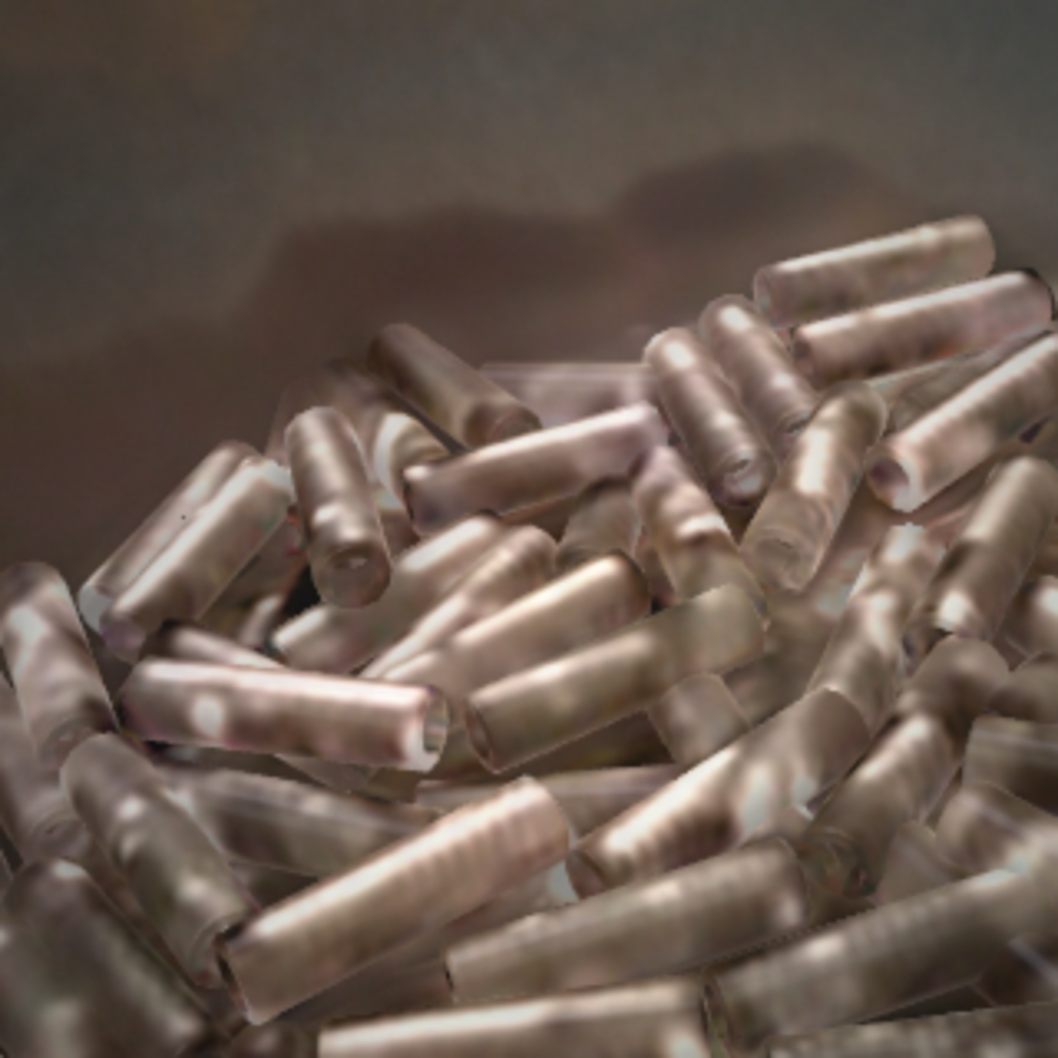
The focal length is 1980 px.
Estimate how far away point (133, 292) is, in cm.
25.8
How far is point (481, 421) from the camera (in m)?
0.24
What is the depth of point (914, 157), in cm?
29.8
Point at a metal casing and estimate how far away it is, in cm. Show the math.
Position in the image: (266, 970)
Edge pixels: (225, 985), (561, 811)
Size in the image = √((561 − 225)² + (985 − 811)²) = 378 px
Physical size ≈ 3.2 cm
Depth = focal length × physical size / size in the image = 1980 × 3.2 / 378 = 16.8 cm
